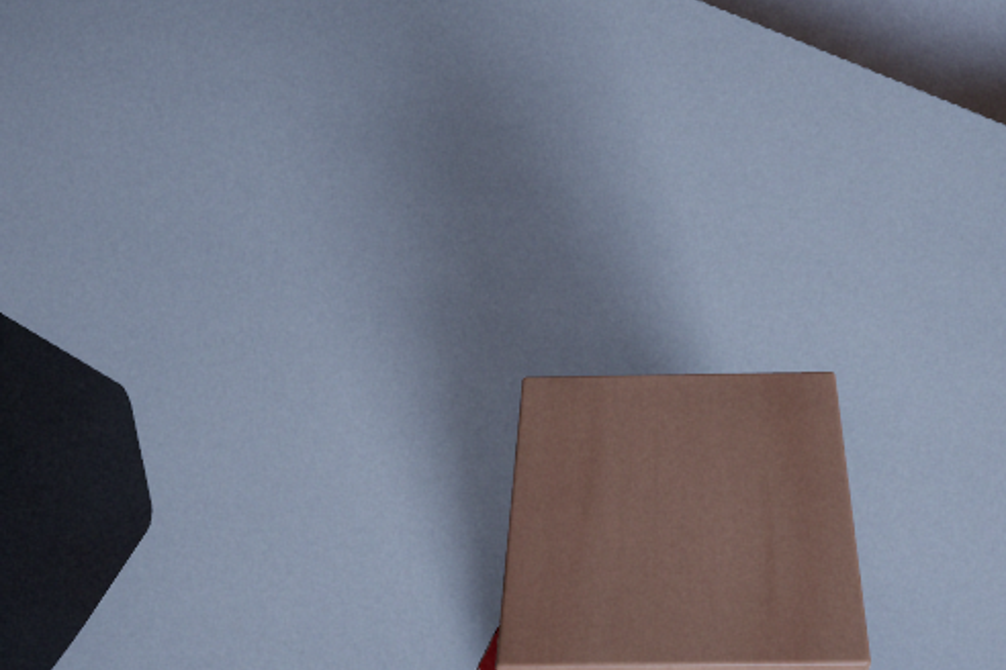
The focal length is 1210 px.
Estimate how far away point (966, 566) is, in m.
0.226
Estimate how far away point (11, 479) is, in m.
0.072
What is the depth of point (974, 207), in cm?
28.9
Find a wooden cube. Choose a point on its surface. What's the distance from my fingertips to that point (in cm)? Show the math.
Where the fingertips would meet: at (644, 447), depth ≈ 9.0 cm
Wooden cube: at (683, 570), depth ≈ 13.0 cm
Forward = object depth − fingertip depth = 13.0 − 9.0 = 4.0 cm
Right of the fingertips ≈ 0.4 cm
Down from the fingertips ≈ 1.7 cm
Straight-line distance = √(forward² + right² + down²) = √(4.0² + 0.4² + 1.7²) = 4.4 cm
